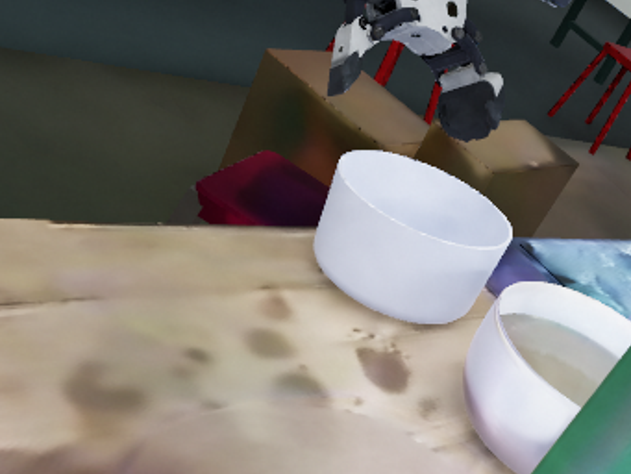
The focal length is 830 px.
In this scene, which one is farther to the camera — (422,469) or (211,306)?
(211,306)

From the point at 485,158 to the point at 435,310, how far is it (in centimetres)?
113.8

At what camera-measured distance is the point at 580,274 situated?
0.923 meters

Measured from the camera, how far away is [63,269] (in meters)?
0.591

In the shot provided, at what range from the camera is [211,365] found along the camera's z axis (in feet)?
1.815

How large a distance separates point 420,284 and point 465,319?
0.300ft

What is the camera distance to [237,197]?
4.552 feet

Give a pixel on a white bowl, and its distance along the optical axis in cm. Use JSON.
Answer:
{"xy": [409, 250], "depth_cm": 64.2}

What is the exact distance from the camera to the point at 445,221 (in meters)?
0.784

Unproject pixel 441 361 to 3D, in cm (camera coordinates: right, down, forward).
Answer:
(10.0, 10.0, 65.2)

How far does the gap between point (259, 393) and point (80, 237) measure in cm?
18.6

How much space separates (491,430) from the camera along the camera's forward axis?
55.9 centimetres

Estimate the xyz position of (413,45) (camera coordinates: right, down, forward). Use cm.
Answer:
(7.6, -14.5, 64.3)

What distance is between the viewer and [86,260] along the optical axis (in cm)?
61.0

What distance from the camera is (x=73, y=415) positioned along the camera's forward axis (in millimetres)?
477

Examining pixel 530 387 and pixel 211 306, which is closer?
pixel 530 387

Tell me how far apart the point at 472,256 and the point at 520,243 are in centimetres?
31.5

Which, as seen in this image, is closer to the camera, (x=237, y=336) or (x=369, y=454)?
(x=369, y=454)
